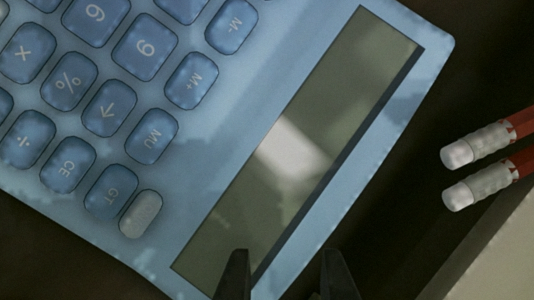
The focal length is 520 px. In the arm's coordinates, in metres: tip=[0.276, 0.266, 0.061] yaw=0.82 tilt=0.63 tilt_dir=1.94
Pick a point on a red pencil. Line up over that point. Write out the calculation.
Red pencil: at (527, 119)
Spot straight below the gripper: (226, 177)
Gap right in the picture ≈ 0.079 m
Gap up in the picture ≈ 0.023 m
Picture right, in the arm's axes = (cos(yaw), sin(yaw)) = (cos(0.82), sin(0.82)) = (0.682, 0.731)
Picture up, in the arm's axes = (-sin(yaw), cos(yaw)) = (-0.731, 0.682)
Move = gap right × picture right + gap up × picture up = 0.079 × (0.682, 0.731) + 0.023 × (-0.731, 0.682) = (0.037, 0.073) m
Goal = tip + move = (0.276, 0.266) + (0.037, 0.073) = (0.313, 0.339) m
Length of the move = √(0.037² + 0.073²) = 0.082 m
Lined up before moving (within 0.02 m)? 0.082 ≥ 0.02, so no
